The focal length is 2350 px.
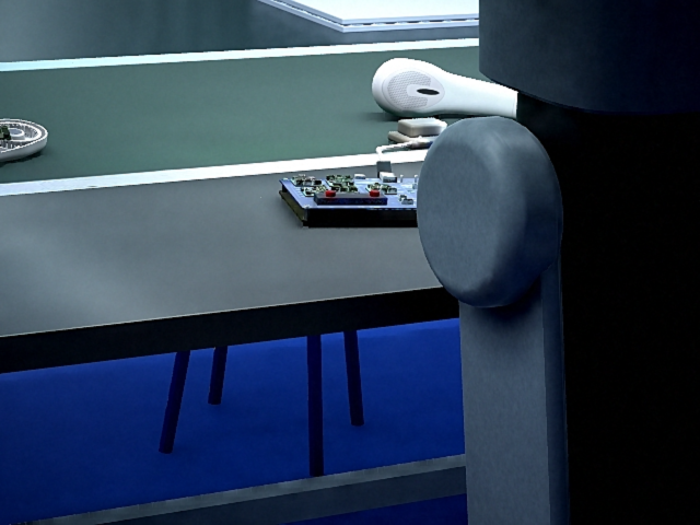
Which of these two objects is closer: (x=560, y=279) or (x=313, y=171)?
(x=560, y=279)

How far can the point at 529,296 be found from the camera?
1739 mm

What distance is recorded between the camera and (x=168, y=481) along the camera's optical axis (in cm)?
346.7

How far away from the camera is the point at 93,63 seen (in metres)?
2.655

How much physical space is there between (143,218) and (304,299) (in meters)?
0.255

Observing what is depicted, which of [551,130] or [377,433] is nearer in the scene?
[551,130]

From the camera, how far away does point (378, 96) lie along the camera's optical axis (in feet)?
8.075

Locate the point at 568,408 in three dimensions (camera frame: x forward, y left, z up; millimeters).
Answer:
(1756, -163, -109)

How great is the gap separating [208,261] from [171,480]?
158.8 cm

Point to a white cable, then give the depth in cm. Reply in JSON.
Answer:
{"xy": [384, 164], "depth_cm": 217.1}

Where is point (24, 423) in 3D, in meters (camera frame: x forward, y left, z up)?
(3.663, 0.507, -0.251)

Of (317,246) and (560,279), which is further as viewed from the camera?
(317,246)

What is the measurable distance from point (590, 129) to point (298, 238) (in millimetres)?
360

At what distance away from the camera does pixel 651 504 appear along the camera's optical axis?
1778mm

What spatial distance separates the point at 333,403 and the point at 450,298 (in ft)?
6.403

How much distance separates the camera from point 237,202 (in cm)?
211.0

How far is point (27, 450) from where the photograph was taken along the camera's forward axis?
11.668 feet

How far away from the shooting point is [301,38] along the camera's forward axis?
287.5 centimetres
